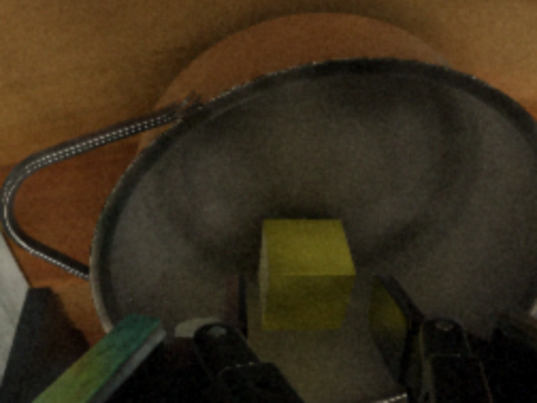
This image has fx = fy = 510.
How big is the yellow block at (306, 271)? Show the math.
Physical span ≈ 4.0 cm
Edges: (306, 219), (306, 329)
Apparent span = 329 − 219 = 110 px
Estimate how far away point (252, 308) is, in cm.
19.8
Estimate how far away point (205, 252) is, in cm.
19.5
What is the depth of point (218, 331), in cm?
12.0
